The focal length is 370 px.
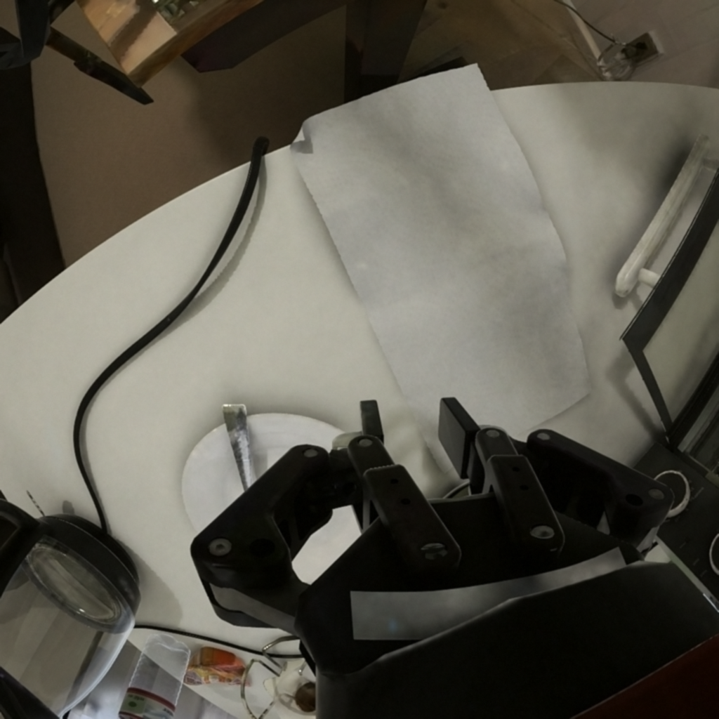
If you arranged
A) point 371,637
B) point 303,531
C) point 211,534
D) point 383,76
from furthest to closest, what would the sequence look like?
point 383,76 > point 303,531 > point 211,534 > point 371,637

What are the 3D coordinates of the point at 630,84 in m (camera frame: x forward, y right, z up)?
(0.196, 0.243, 0.246)

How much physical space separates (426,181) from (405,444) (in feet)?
0.621

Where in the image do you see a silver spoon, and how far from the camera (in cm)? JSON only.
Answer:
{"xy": [242, 449], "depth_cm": 24.3}

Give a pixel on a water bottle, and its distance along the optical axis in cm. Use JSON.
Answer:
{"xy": [164, 658], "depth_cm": 29.7}

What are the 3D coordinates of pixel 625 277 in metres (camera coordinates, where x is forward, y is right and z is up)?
(0.220, 0.200, 0.062)

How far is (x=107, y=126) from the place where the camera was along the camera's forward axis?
0.780 meters

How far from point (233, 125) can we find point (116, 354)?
88.4cm

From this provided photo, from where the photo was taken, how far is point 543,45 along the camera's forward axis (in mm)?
773

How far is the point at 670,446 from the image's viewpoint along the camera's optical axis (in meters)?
0.257

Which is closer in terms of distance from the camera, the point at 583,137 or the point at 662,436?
the point at 583,137

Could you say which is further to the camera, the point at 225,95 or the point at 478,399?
the point at 225,95

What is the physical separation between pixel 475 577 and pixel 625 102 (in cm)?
36.6

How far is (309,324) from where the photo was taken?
0.797 feet

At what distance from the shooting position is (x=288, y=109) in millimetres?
825

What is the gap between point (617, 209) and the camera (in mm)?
229

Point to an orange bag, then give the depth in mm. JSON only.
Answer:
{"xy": [212, 667], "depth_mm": 327}

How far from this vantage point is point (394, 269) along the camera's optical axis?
23.1 centimetres

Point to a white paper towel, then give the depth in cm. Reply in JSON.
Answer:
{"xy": [433, 215], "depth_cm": 22.5}

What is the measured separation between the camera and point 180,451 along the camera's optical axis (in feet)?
0.865

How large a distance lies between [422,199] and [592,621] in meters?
0.236
